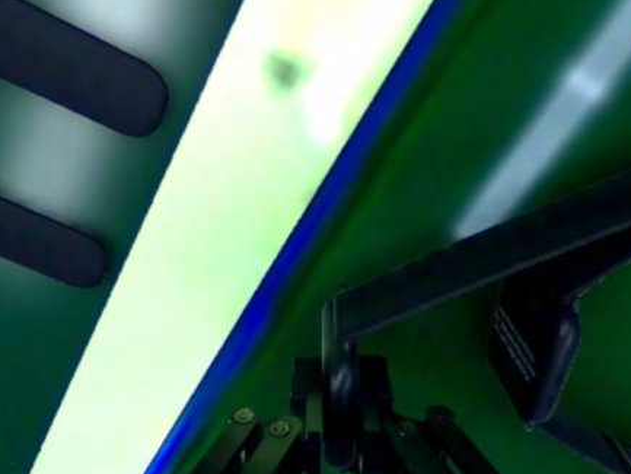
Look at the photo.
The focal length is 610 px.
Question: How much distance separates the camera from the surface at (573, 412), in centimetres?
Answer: 22.3

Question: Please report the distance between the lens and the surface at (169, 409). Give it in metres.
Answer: 0.218

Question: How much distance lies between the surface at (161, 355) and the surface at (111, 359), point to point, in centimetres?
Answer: 1.7

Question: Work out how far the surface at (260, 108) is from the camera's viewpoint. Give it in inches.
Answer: 6.5

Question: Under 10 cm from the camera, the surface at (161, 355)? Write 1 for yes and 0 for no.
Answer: 0

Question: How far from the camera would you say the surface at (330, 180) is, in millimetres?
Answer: 180

